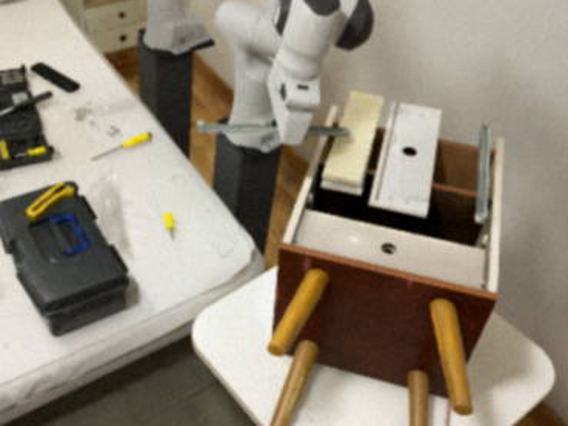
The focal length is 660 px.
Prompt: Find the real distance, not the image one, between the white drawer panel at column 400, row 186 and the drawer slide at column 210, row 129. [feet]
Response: ~1.3 feet

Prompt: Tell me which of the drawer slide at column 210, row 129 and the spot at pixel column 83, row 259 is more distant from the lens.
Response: The spot at pixel column 83, row 259

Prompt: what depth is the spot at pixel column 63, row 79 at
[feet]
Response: ~6.9 feet

